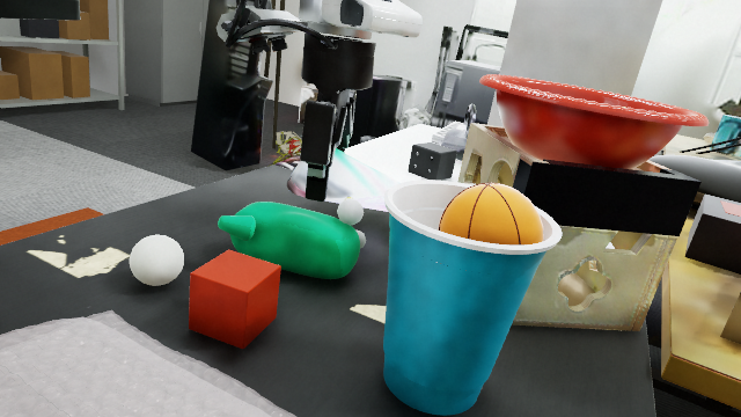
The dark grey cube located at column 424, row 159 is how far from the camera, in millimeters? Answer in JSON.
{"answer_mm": 1070}
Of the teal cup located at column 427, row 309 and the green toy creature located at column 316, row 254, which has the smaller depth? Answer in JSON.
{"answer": "teal cup"}
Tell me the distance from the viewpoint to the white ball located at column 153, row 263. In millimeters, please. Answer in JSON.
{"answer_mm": 363}
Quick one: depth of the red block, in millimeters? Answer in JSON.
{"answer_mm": 321}
